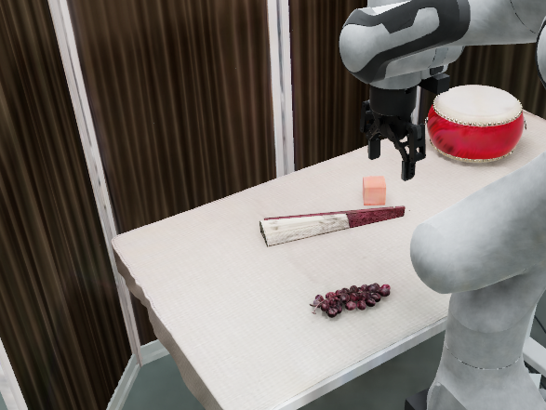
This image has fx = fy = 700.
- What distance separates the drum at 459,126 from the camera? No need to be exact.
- 1.7 metres
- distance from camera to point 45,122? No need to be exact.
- 1.5 metres
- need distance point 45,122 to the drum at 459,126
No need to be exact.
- 1.0 metres
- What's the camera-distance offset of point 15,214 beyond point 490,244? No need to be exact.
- 0.6 metres
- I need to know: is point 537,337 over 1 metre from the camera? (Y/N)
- Y
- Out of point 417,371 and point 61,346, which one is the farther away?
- point 417,371
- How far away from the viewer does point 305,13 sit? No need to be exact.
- 1.9 metres
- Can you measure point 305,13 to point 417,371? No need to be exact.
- 1.1 metres
